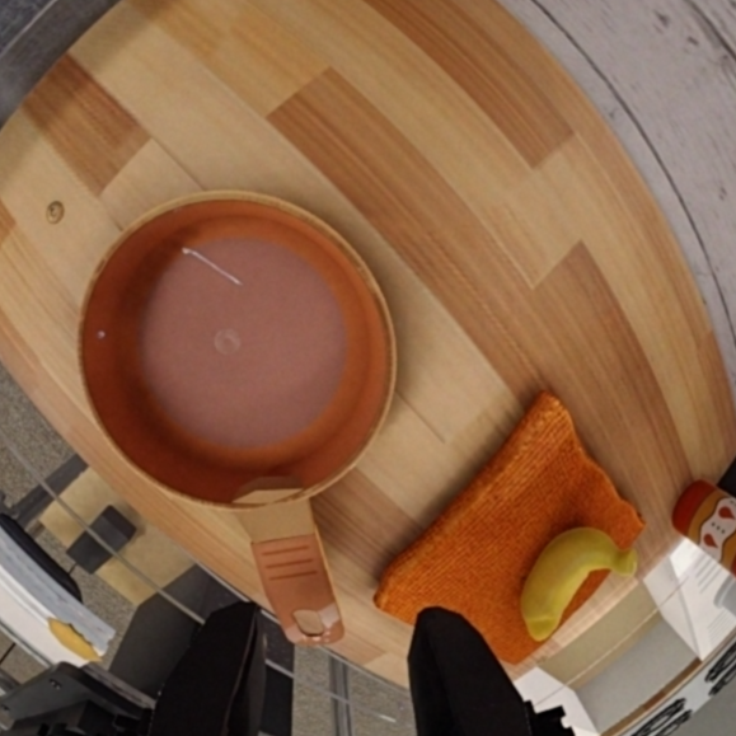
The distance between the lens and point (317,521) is six inches.
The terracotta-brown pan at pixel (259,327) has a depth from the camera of five inches.
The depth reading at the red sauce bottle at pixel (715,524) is six inches.
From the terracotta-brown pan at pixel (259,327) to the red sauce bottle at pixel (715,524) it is nine inches.
